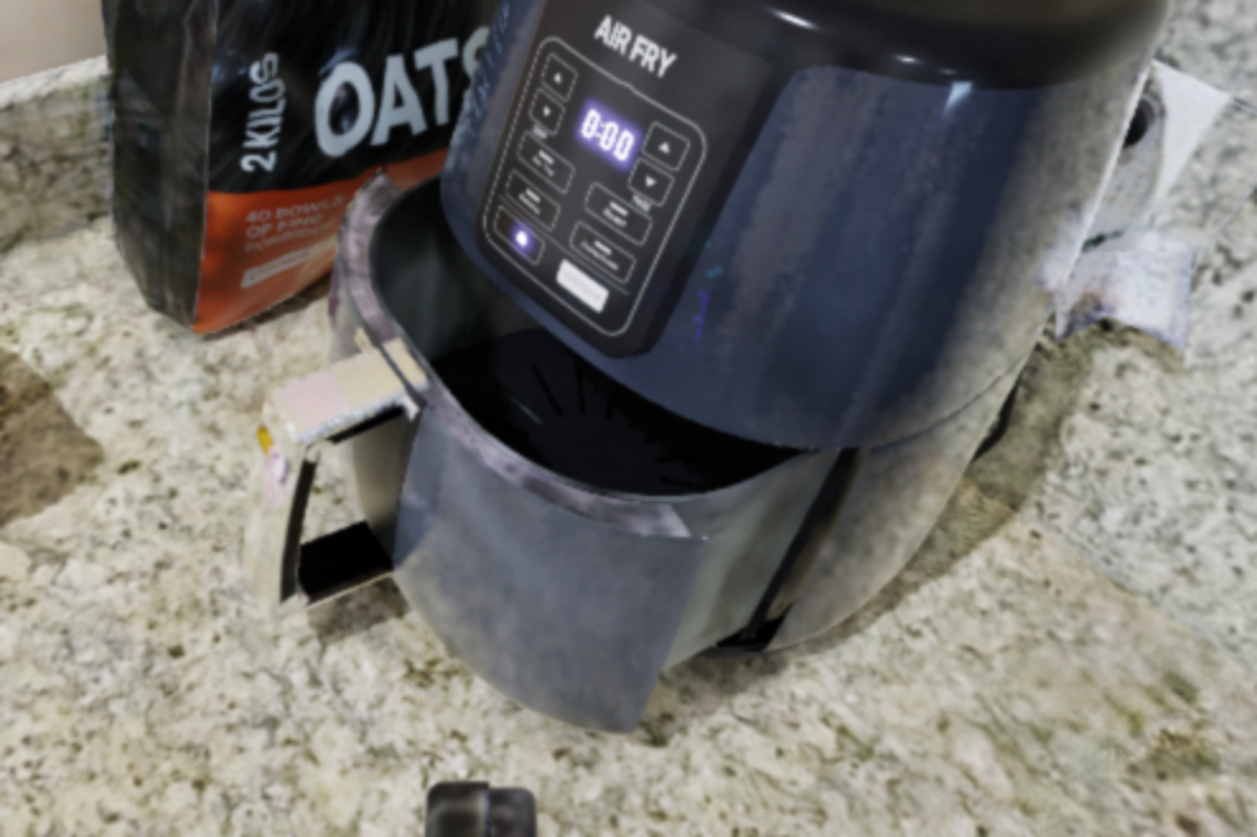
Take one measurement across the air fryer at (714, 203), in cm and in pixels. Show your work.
Actual span: about 25.1 cm
Endpoints: (463, 107), (1042, 330)
Apparent span = sqrt((1042 - 463)^2 + (330 - 107)^2) = 620 px
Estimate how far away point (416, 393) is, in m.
0.404
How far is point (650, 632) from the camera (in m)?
0.409
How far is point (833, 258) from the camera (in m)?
0.366
